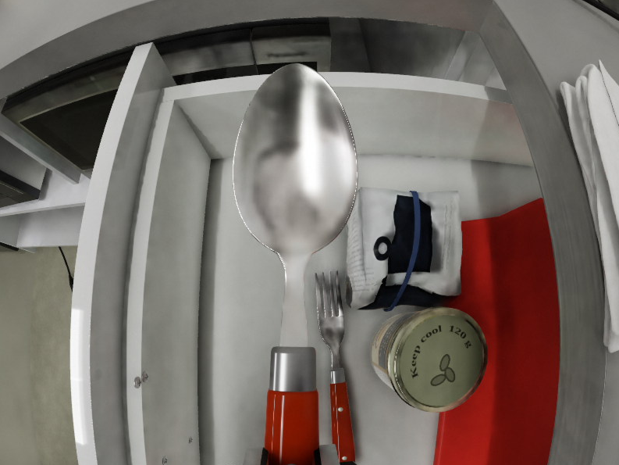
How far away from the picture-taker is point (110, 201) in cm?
16.9

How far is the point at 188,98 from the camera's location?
22.6 centimetres

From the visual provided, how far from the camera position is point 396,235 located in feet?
0.78

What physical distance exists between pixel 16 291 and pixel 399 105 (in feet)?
5.73

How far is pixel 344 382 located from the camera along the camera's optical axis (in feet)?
0.83

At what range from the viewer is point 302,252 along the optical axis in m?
0.10

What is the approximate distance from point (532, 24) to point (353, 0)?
140 mm

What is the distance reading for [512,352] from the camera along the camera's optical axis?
0.827 feet

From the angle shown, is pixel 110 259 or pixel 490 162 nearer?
pixel 110 259

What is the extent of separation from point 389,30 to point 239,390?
22.97 inches

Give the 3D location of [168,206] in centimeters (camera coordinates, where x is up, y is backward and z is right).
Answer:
(2.1, -22.2, -10.9)

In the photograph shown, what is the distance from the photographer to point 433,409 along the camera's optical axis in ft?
0.56

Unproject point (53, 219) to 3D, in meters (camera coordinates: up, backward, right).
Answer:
(0.071, -0.975, -1.056)

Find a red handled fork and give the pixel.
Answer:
[332, 334]

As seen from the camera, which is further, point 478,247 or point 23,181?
point 23,181

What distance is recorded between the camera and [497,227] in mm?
289

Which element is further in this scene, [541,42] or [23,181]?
[23,181]

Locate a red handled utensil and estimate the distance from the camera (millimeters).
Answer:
(304, 143), 103 millimeters

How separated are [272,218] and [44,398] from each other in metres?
1.59
